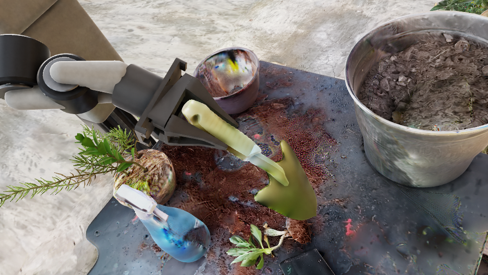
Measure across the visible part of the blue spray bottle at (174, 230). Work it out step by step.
Real span ≈ 7.8 cm
Edges: (162, 249), (187, 212)
Span in pixels = √((187 − 162)² + (249 − 212)²) = 45 px
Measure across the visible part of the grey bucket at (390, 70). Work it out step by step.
Real span ≈ 30.4 cm
Edges: (416, 13), (416, 187)
Span in pixels = 187 − 13 = 174 px
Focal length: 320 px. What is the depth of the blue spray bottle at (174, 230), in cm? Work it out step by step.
Depth = focal length × real span ÷ span in pixels = 320 × 7.8 ÷ 45 = 55.5 cm
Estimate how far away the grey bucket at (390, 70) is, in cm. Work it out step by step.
Depth = focal length × real span ÷ span in pixels = 320 × 30.4 ÷ 174 = 55.9 cm
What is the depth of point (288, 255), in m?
0.604
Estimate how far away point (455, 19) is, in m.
0.535
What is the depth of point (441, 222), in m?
0.561
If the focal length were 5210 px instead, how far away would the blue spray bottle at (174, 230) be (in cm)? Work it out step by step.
Depth = focal length × real span ÷ span in pixels = 5210 × 7.8 ÷ 45 = 903.1 cm
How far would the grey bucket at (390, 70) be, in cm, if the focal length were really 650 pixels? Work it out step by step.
Depth = focal length × real span ÷ span in pixels = 650 × 30.4 ÷ 174 = 113.6 cm
